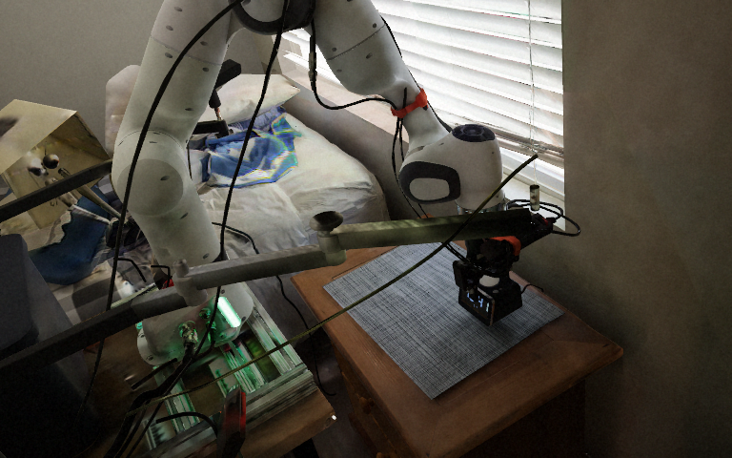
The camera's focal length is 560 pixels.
the spot at pixel [411, 373] camera range: 41.7 inches.
depth reading for the spot at pixel [66, 282]: 58.9 inches.
greater camera distance (the spot at pixel [160, 298], the spot at pixel [284, 134]): The spot at pixel [284, 134].
the spot at pixel [287, 18] depth (from camera): 30.2 inches.
the spot at pixel [134, 288] depth from viewpoint: 58.2 inches.
the spot at pixel [183, 5] camera distance: 31.1 inches.
the spot at pixel [160, 298]–the spot at pixel [284, 134] distance: 59.5 inches.
estimated 3D distance, the spot at pixel [134, 288] to the spot at pixel [66, 282]: 7.6 inches.
